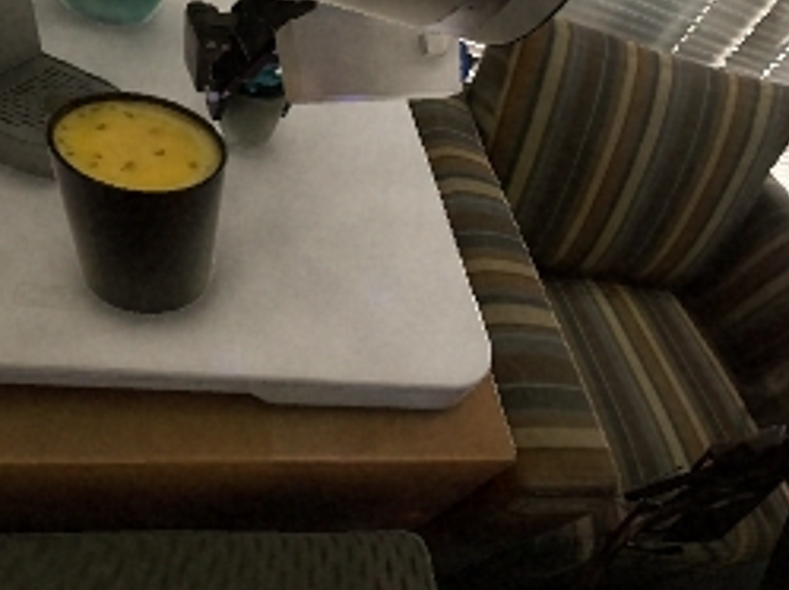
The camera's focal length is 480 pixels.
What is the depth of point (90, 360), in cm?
28.9
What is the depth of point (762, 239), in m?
0.869
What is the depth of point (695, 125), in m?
0.780
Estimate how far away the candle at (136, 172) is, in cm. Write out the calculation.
True span ≈ 12.8 cm
Endpoints: (136, 91), (136, 313)
Apparent span = 313 - 91 = 222 px
Depth = focal length · true span / apparent span = 480 · 12.8 / 222 = 27.7 cm
